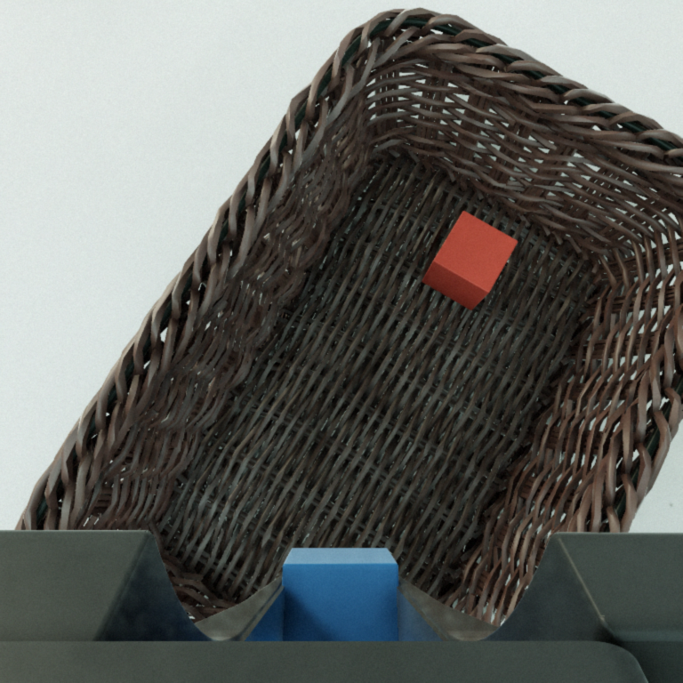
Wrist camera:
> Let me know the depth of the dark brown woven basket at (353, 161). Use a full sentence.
Seen from the camera, the dark brown woven basket at (353, 161) lies at a depth of 275 mm.
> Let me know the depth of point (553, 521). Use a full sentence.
Seen from the camera, point (553, 521) lies at a depth of 226 mm.
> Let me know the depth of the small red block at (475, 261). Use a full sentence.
Seen from the camera, the small red block at (475, 261) lies at a depth of 245 mm.
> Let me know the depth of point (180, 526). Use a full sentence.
Seen from the camera, point (180, 526) lies at a depth of 254 mm.
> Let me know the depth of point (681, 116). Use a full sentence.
Seen from the camera, point (681, 116) lies at a depth of 313 mm.
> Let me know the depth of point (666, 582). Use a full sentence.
Seen from the camera, point (666, 582) lies at a depth of 45 mm.
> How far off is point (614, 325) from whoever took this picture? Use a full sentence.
Measured from the camera, point (614, 325) is 261 mm away.
